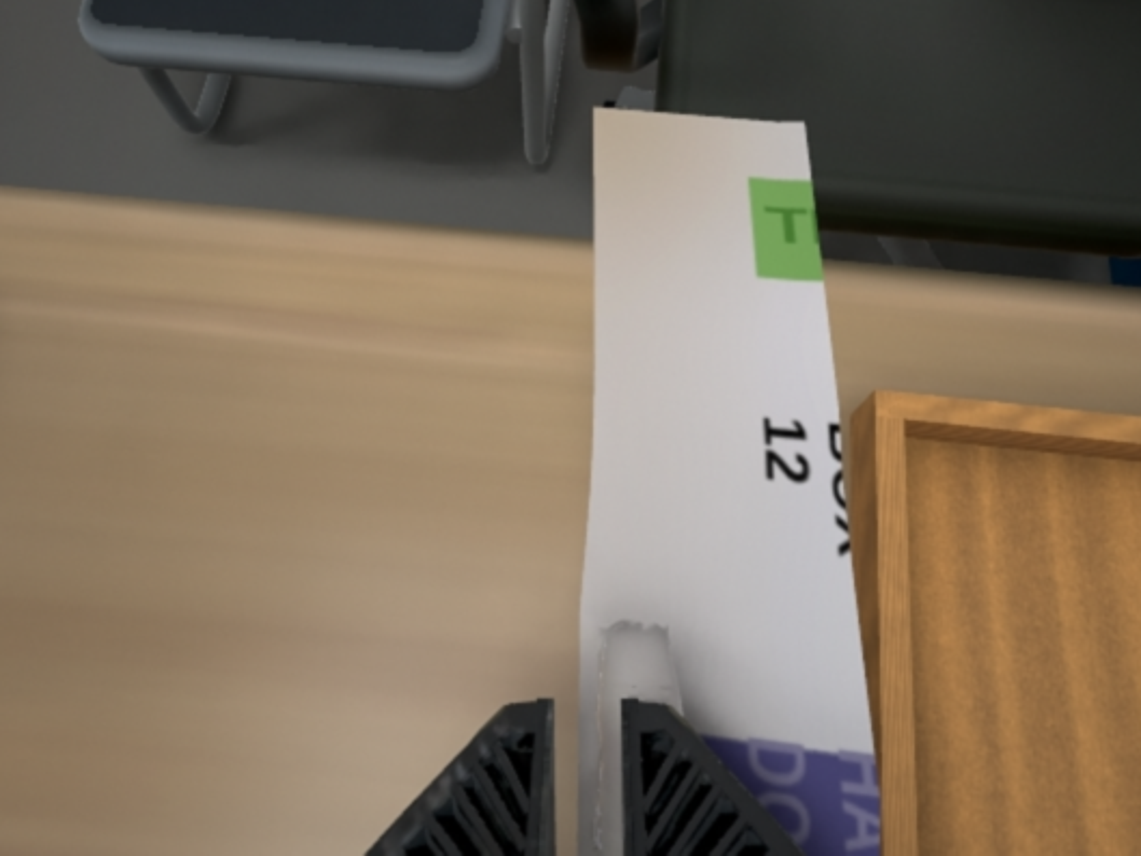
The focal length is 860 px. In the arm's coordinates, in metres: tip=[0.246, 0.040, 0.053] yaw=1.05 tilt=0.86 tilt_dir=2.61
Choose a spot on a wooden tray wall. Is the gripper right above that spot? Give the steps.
Wooden tray wall: at (965, 419)
Where the gripper would land: (606, 725)
Gap right in the image: about 0.102 m
Gap up in the image: about 0.080 m
Image right, in the arm's axes = (cos(yaw), sin(yaw)) = (cos(1.05), sin(1.05)) = (0.498, 0.867)
Image up, in the arm's axes = (-sin(yaw), cos(yaw)) = (-0.867, 0.498)
Move = gap right * image right + gap up * image up = 0.102 * (0.498, 0.867) + 0.080 * (-0.867, 0.498) = (-0.019, 0.128) m
New position = tip + move = (0.246, 0.040) + (-0.019, 0.128) = (0.227, 0.168) m
Distance to move = sqrt((-0.019)^2 + 0.128^2) = 0.129 m
Lined up (within 0.02 m)? 0.129 >= 0.02, so no
